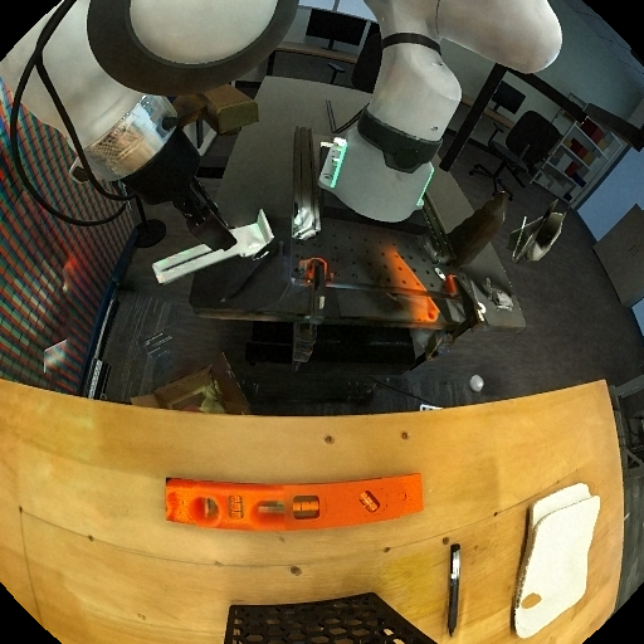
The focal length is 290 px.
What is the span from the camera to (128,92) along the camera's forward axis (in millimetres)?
120

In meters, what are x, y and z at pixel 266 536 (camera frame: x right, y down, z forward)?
(-0.049, 0.188, 0.197)

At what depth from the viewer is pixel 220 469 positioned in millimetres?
218

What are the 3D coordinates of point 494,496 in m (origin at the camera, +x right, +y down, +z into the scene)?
(0.205, 0.207, 0.250)

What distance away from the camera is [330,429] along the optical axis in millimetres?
258

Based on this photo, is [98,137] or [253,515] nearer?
[98,137]

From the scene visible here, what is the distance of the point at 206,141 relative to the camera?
171.0 centimetres

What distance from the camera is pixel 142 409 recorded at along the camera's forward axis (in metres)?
0.224

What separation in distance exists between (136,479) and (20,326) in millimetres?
740

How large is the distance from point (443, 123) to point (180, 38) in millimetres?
333

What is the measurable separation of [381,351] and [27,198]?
99.9cm

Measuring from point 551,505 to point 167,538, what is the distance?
1.513 feet

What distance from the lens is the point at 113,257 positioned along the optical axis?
1.015 metres

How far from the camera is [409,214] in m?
0.421

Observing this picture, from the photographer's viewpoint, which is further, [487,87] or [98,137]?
[487,87]

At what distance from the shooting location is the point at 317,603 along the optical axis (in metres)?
0.167

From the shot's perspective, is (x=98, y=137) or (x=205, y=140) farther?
(x=205, y=140)

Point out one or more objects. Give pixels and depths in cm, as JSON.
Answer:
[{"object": "white bracket", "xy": [245, 234], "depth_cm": 39.7}, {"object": "white towel", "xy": [575, 517], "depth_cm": 22.9}, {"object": "black basket", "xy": [377, 604], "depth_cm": 15.8}, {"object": "orange spirit level", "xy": [201, 510], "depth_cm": 18.2}, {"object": "pen", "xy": [452, 610], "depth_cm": 16.8}]
